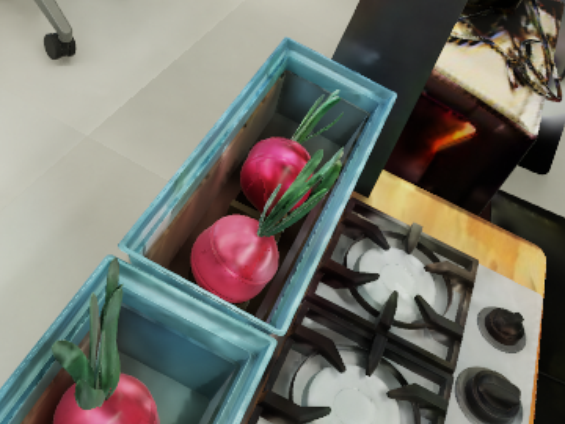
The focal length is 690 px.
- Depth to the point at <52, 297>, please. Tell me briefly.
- 1170 mm from the camera.
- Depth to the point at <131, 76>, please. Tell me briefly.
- 1610 mm from the camera.
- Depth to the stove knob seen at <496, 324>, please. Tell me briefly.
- 607 mm from the camera.
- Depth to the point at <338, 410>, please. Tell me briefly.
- 509 mm from the camera.
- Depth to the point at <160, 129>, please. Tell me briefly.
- 1520 mm from the camera.
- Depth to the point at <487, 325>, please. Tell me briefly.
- 612 mm from the camera.
